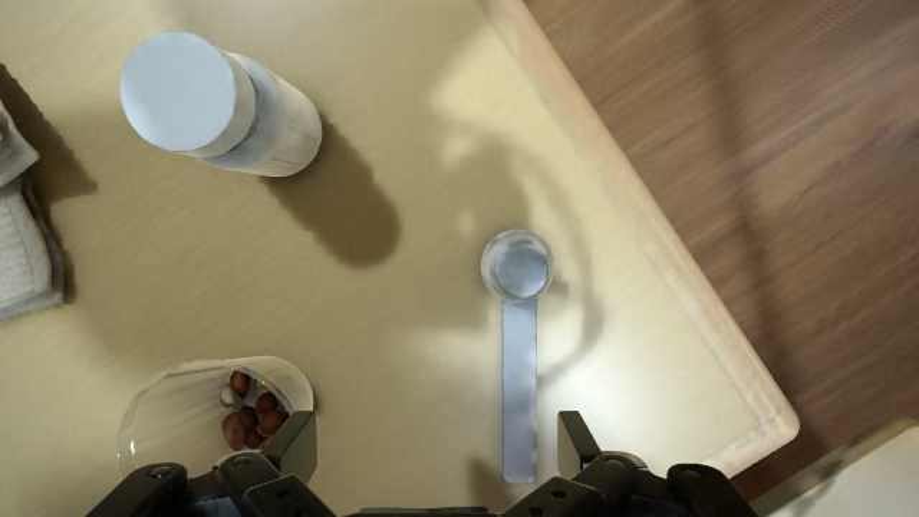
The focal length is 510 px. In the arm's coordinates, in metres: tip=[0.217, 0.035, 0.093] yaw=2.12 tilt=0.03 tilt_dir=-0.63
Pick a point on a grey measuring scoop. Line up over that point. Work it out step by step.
Grey measuring scoop: pixel (526, 260)
Going straight down, the gripper lands at: (450, 349)
Error right in the picture ≈ 0.040 m
Error up in the picture ≈ 0.055 m
Picture right, in the arm's axes = (cos(yaw), sin(yaw)) = (cos(2.12), sin(2.12)) = (-0.522, 0.853)
Picture up, in the arm's axes = (-sin(yaw), cos(yaw)) = (-0.853, -0.522)
Move = error right × picture right + error up × picture up = 0.040 × (-0.522, 0.853) + 0.055 × (-0.853, -0.522) = (-0.068, 0.005) m
Goal = tip + move = (0.217, 0.035) + (-0.068, 0.005) = (0.149, 0.040) m
Length of the move = √((-0.068)² + 0.005²) = 0.068 m
Already lined up (within 0.02 m)? 0.068 ≥ 0.02, so no
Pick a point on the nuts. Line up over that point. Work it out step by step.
Nuts: pixel (237, 428)
Going straight down, the gripper lands at: (450, 349)
Error right in the picture ≈ -0.120 m
Error up in the picture ≈ -0.044 m
Picture right, in the arm's axes = (cos(yaw), sin(yaw)) = (cos(2.12), sin(2.12)) = (-0.522, 0.853)
Picture up, in the arm's axes = (-sin(yaw), cos(yaw)) = (-0.853, -0.522)
Move = error right × picture right + error up × picture up = -0.120 × (-0.522, 0.853) + (-0.044) × (-0.853, -0.522) = (0.100, -0.079) m
Goal = tip + move = (0.217, 0.035) + (0.100, -0.079) = (0.317, -0.044) m
Length of the move = √(0.100² + (-0.079)²) = 0.127 m
Already lined up (within 0.02 m)? 0.127 ≥ 0.02, so no
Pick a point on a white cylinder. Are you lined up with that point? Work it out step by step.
White cylinder: pixel (197, 99)
Going straight down, the gripper lands at: (450, 349)
Error right in the picture ≈ -0.089 m
Error up in the picture ≈ 0.120 m
Picture right, in the arm's axes = (cos(yaw), sin(yaw)) = (cos(2.12), sin(2.12)) = (-0.522, 0.853)
Picture up, in the arm's axes = (-sin(yaw), cos(yaw)) = (-0.853, -0.522)
Move = error right × picture right + error up × picture up = -0.089 × (-0.522, 0.853) + 0.120 × (-0.853, -0.522) = (-0.056, -0.139) m
Goal = tip + move = (0.217, 0.035) + (-0.056, -0.139) = (0.161, -0.104) m
Length of the move = √((-0.056)² + (-0.139)²) = 0.150 m
Lined up (within 0.02 m)? 0.150 ≥ 0.02, so no
